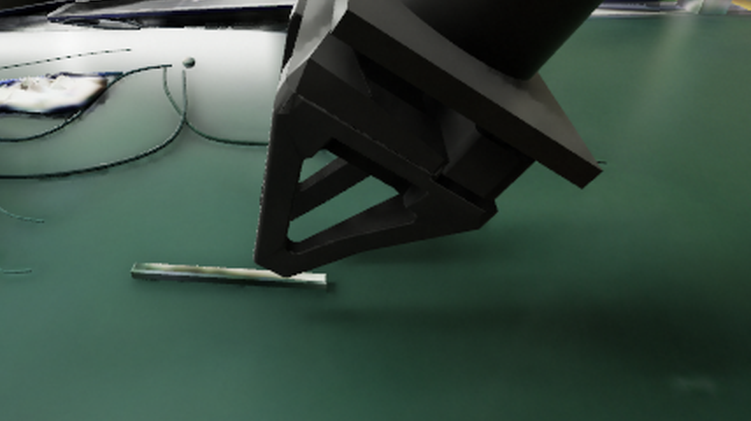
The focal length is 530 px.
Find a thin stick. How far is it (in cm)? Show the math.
Pixel: (214, 274)
Edges: (131, 270), (325, 282)
Size in pixels = sqrt((325 - 131)^2 + (282 - 270)^2) = 194 px
Real size: about 7.7 cm
Depth = focal length * real size / size in pixels = 530 * 7.7 / 194 = 21.0 cm
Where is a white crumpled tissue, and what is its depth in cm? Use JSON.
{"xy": [58, 99], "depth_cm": 32.2}
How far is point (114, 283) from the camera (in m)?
0.212
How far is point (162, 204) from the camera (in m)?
0.255
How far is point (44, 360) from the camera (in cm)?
18.3
